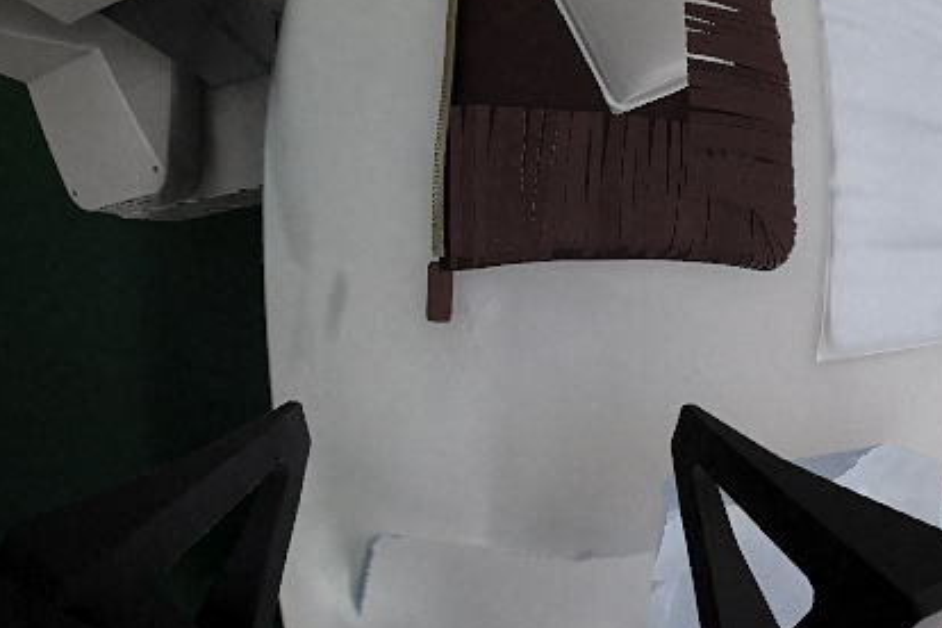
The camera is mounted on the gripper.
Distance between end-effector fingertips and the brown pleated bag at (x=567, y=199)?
127 mm
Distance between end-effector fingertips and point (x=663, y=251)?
148 mm
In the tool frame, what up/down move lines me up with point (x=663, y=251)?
10 mm down
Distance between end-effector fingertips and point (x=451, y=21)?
192 mm
